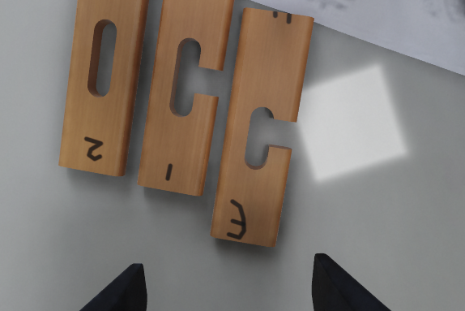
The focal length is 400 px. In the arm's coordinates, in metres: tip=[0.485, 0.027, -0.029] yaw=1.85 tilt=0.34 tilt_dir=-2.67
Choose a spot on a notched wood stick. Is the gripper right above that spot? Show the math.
Notched wood stick: pixel (256, 200)
Where the gripper would land: (238, 221)
Error right in the image ≈ 0.007 m
Error up in the image ≈ 0.009 m
Image right, in the arm's axes = (cos(yaw), sin(yaw)) = (cos(1.85), sin(1.85)) = (-0.276, 0.961)
Image up, in the arm's axes = (-sin(yaw), cos(yaw)) = (-0.961, -0.276)
Move = error right × image right + error up × image up = 0.007 × (-0.276, 0.961) + 0.009 × (-0.961, -0.276) = (-0.011, 0.004) m
New position = tip + move = (0.485, 0.027) + (-0.011, 0.004) = (0.474, 0.031) m
Distance to move = √((-0.011)² + 0.004²) = 0.012 m
Lined up (within 0.02 m)? 0.012 < 0.02, so yes
